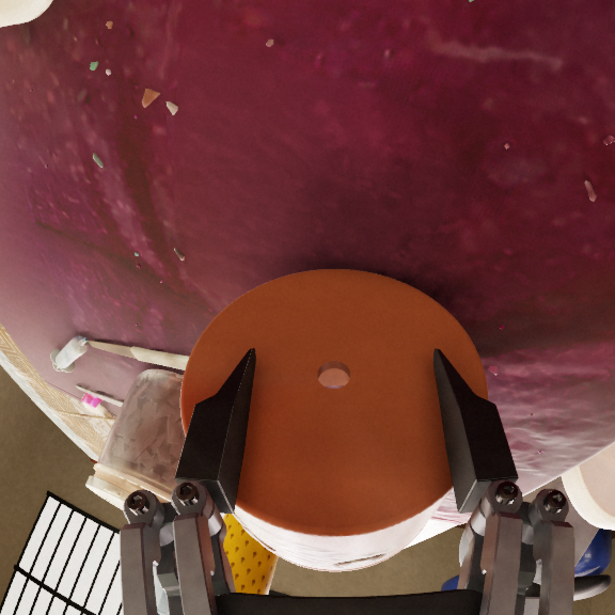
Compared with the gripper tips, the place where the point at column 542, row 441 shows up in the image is lower.
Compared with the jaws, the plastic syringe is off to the left.
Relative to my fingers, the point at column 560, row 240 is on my right.
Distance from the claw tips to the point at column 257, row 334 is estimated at 4 cm.
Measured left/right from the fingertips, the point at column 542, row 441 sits 14 cm right.
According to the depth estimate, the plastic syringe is 32 cm from the camera.
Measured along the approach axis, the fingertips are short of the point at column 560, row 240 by 2 cm.
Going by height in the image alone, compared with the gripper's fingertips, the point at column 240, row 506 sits lower.
